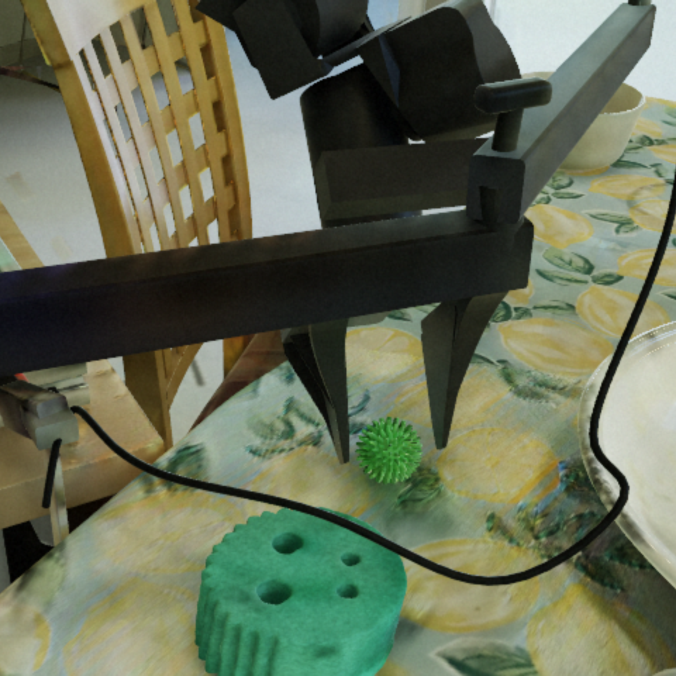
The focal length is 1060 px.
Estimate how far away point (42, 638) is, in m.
0.51
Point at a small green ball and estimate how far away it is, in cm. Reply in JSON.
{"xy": [400, 442], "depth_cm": 60.0}
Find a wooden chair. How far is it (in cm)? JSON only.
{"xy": [206, 59], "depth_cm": 126.0}
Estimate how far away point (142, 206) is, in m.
1.08
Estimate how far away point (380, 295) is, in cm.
37.4
